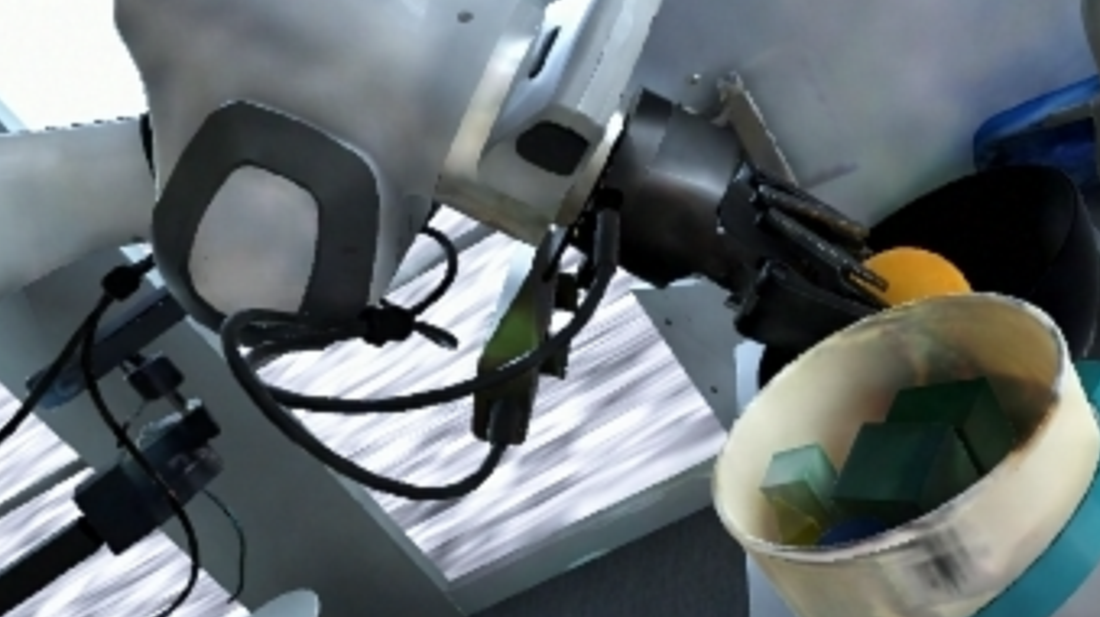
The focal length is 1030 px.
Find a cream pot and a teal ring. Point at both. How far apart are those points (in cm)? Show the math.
Cream pot: at (861, 592), depth ≈ 30.1 cm
Teal ring: at (1088, 534), depth ≈ 29.9 cm
Gap in the image plane ≈ 6.8 cm
Depth gap = 30.1 - 29.9 = 0.2 cm
Distance = √(gap in the image plane² + depth gap²) = √(6.8² + 0.2²) = 6.8 cm
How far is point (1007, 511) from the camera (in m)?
0.287
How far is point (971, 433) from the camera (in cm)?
35.7
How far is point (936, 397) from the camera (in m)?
0.375
